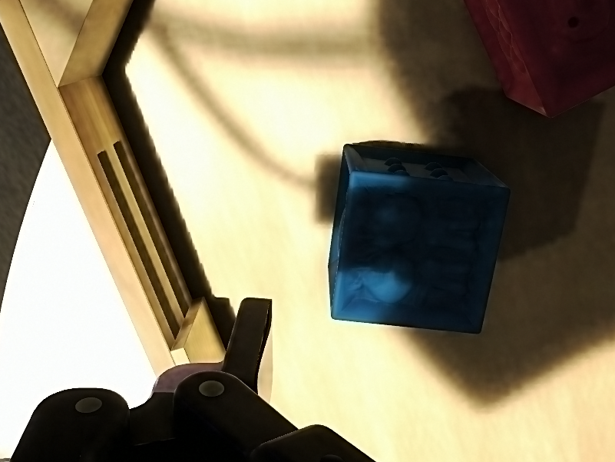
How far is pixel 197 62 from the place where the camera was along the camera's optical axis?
0.270 meters

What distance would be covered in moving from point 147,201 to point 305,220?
0.212 ft

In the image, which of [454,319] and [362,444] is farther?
[362,444]

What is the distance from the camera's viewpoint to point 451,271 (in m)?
0.241

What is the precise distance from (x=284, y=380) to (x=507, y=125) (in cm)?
14.5

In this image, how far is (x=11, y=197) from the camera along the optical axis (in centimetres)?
105.4

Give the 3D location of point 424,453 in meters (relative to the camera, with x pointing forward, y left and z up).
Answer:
(0.321, -0.054, -0.103)

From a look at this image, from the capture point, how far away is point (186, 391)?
0.363ft

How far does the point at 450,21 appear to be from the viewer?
0.265 metres

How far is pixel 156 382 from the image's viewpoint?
12.4cm

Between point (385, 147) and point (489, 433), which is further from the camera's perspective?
point (489, 433)

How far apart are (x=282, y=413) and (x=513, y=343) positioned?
0.108 meters

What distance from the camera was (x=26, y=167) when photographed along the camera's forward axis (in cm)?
103.9

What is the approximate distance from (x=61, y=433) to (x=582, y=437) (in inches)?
11.01

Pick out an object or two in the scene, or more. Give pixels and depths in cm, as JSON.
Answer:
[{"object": "blue block", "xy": [408, 256], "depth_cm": 24.1}]

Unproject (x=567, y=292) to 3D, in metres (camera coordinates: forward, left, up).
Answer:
(0.297, -0.111, -0.026)

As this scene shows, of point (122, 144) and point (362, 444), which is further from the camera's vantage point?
point (362, 444)

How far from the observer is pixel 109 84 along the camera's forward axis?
27.3 centimetres
